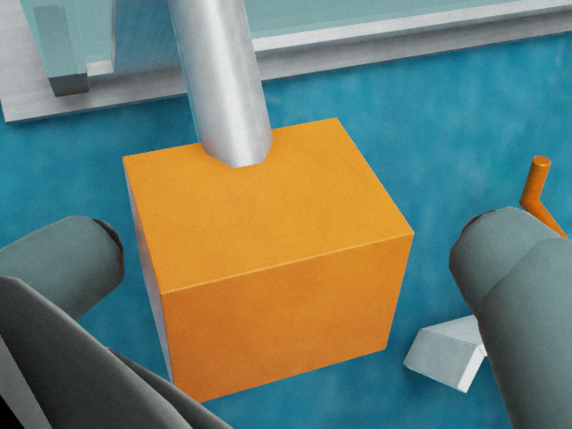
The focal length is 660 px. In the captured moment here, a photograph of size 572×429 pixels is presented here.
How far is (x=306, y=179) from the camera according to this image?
8.8 centimetres

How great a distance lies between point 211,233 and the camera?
8.0 cm

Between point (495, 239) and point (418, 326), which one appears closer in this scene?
point (495, 239)

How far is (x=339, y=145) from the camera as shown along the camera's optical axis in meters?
0.094

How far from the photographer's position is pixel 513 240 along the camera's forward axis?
3.62 inches

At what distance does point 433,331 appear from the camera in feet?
0.570

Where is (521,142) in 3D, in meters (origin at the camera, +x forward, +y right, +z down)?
(0.190, 0.068, -0.021)

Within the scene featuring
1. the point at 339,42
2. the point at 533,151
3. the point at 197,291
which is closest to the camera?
the point at 197,291

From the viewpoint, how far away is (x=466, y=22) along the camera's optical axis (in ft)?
0.586

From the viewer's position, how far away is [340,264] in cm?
8.1

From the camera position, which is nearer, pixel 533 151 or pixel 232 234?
pixel 232 234

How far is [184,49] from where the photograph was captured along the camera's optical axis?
0.297ft

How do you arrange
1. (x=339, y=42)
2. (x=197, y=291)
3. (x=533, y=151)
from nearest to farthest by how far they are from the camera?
(x=197, y=291) < (x=339, y=42) < (x=533, y=151)

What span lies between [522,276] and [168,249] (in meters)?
0.047

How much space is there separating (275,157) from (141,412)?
0.064 metres

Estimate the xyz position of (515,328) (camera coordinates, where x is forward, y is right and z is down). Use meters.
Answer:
(0.085, 0.030, 0.015)

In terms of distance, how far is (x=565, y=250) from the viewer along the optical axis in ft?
0.293

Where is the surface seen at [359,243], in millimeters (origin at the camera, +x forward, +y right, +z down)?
(80, 9, 4)

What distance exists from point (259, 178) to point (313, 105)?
90 mm

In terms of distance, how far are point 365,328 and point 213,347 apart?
0.023 meters

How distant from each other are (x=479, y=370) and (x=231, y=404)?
0.232 ft

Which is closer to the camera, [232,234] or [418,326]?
[232,234]

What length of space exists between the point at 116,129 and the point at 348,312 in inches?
3.70
